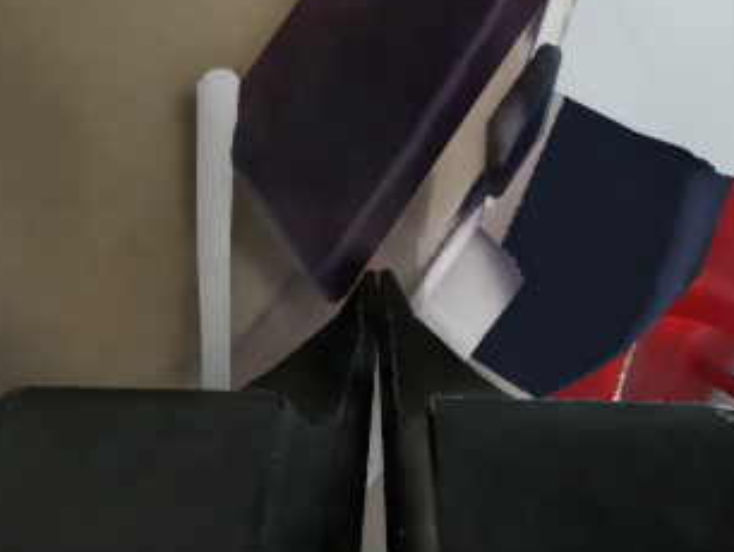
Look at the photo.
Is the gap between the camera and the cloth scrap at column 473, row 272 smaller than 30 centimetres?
yes
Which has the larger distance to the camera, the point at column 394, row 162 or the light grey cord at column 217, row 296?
My answer is the point at column 394, row 162.
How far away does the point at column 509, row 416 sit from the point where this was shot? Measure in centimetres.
3.1 centimetres.
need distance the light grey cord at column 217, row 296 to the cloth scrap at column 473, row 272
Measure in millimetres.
Straight line: 165 millimetres.
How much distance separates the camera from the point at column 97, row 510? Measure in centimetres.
It's about 3.0 centimetres away.
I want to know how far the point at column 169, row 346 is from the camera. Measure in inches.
Around 3.7 inches.
